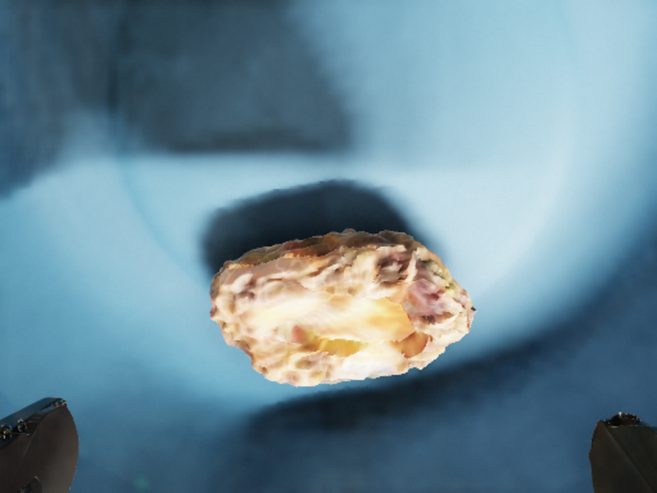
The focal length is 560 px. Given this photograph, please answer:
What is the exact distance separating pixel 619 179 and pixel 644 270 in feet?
0.08

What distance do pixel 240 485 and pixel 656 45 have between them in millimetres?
151

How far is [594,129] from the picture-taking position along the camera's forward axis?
0.14 m

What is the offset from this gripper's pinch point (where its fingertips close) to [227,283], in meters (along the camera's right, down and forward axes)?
(-0.027, -0.023, 0.044)

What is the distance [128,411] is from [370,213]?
0.09m

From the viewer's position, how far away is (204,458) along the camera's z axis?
0.15 meters

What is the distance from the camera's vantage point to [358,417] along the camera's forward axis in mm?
168

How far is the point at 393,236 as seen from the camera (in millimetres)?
140

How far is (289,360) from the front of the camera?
150 mm

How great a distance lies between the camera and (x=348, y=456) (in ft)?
0.53

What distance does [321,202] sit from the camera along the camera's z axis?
0.503ft

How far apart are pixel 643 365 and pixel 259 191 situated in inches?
4.18

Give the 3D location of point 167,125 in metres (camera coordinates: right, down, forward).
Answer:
(-0.042, -0.032, 0.148)

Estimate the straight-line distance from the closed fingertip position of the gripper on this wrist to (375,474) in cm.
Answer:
7.0

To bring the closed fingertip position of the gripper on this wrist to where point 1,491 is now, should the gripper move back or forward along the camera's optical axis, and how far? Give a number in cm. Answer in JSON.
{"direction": "back", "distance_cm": 2.0}

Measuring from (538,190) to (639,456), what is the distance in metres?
0.08

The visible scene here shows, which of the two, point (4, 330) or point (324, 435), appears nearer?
point (4, 330)

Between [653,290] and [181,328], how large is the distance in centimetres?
12.8

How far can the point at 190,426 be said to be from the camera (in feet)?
0.52

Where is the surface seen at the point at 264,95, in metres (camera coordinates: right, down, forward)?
(-0.016, -0.038, 0.144)

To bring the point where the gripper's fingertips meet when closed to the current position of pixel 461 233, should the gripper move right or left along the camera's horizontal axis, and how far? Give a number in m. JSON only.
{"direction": "right", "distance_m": 0.034}

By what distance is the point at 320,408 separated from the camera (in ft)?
0.56

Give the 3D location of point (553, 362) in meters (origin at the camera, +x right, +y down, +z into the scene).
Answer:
(0.062, 0.032, 0.155)

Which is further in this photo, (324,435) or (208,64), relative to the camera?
(324,435)
